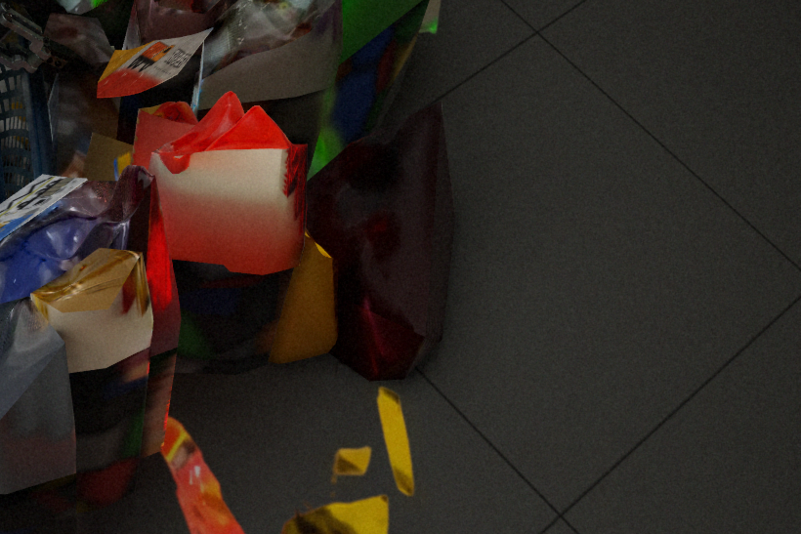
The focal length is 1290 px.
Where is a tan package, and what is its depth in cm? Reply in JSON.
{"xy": [118, 323], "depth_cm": 81.6}
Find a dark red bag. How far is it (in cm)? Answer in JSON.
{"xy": [378, 247], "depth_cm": 113.9}
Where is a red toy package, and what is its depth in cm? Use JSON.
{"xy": [218, 158], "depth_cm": 87.4}
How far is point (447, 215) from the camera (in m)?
1.232
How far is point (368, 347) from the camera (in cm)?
116.3
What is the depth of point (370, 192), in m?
1.154
